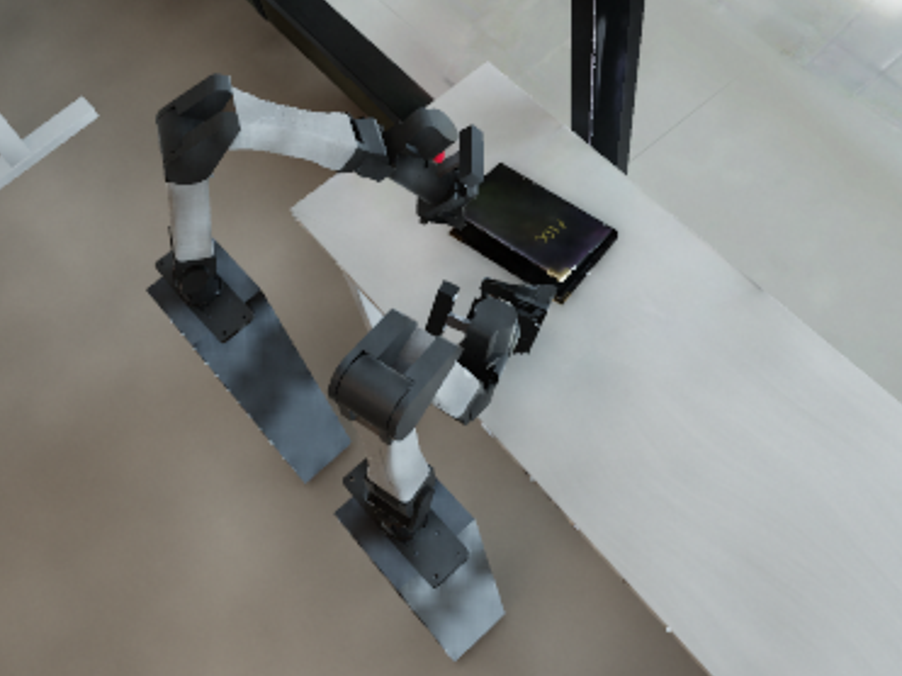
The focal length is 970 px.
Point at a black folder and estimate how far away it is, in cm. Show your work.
Pixel: (540, 244)
Edge pixels: (509, 271), (558, 194)
Size in pixels = sqrt((558 - 509)^2 + (271 - 194)^2) = 91 px
Real size ≈ 15.1 cm
Depth = focal length * real size / size in pixels = 970 * 15.1 / 91 = 161.0 cm
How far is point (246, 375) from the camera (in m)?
1.703
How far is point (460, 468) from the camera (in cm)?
215.1
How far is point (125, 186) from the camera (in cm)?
269.8
